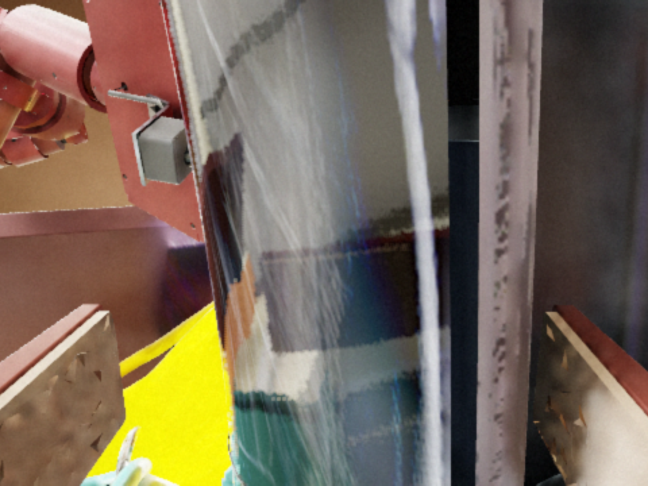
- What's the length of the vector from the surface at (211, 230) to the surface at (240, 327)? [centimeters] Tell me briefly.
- Best guess: 1.8 cm.
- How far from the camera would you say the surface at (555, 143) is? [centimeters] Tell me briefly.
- 15.5 cm, roughly.
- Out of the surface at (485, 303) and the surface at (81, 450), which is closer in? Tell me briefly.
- The surface at (485, 303) is closer to the camera.
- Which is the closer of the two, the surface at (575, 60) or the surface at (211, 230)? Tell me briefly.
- It looks like the surface at (211, 230) is nearer.
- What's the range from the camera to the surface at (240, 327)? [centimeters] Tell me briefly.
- It's about 9.7 cm away.
